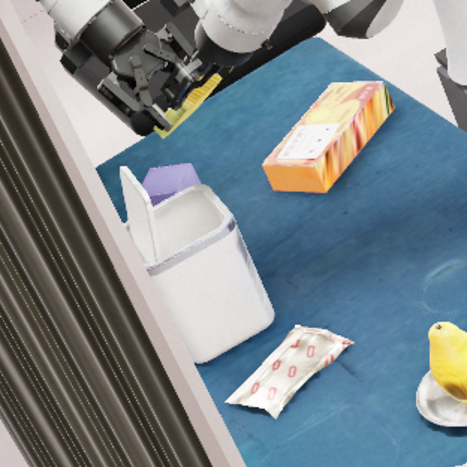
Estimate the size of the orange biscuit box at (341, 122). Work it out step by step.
Actual size ~ 21.5 cm
Edges: (283, 191), (376, 82)
Size in the image = sqrt((376 - 283)**2 + (191 - 82)**2) = 143 px
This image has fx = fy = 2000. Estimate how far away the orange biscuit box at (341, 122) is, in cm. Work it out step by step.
Distance = focal length * actual size / size in the image = 2000 * 21.5 / 143 = 300.7 cm
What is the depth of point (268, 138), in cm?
299.2
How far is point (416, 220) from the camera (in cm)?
267.5
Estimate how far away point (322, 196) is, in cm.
280.9
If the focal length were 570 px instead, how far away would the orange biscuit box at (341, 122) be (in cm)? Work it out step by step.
Distance = focal length * actual size / size in the image = 570 * 21.5 / 143 = 85.7 cm
